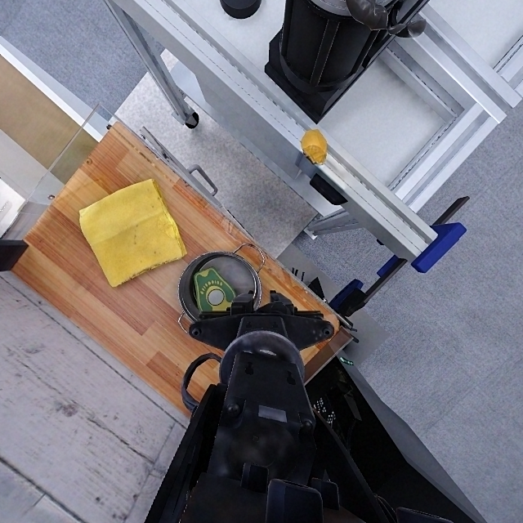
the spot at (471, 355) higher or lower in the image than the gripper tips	Lower.
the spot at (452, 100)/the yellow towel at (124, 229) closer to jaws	The yellow towel.
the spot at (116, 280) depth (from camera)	25 cm.
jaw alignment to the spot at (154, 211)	Left: 14 cm, up: 10 cm.
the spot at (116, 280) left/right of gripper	Left.
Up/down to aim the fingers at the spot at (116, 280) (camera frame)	Up.
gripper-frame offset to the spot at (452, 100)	Right: 26 cm, up: 26 cm, forward: 8 cm.
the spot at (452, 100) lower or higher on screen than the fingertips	Higher.
